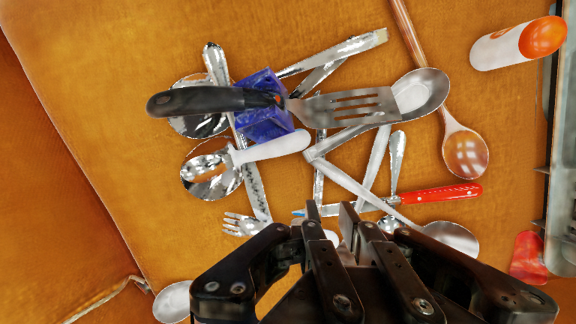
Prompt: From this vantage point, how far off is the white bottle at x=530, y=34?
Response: ~15.8 cm

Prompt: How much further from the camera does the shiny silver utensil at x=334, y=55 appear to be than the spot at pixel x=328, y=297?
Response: ~13.2 cm

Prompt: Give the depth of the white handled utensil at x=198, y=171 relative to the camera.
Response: ~19.7 cm

